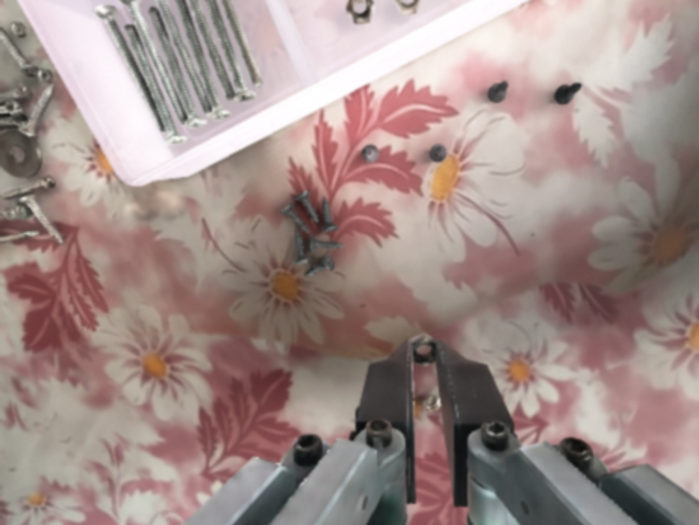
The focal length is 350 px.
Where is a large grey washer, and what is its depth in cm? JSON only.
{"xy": [32, 158], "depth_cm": 16.9}
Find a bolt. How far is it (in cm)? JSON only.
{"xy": [179, 79], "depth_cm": 15.2}
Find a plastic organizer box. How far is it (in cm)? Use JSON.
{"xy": [304, 40], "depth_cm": 15.1}
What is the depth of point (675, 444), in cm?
17.9
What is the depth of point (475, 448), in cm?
6.4
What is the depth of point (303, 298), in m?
0.177
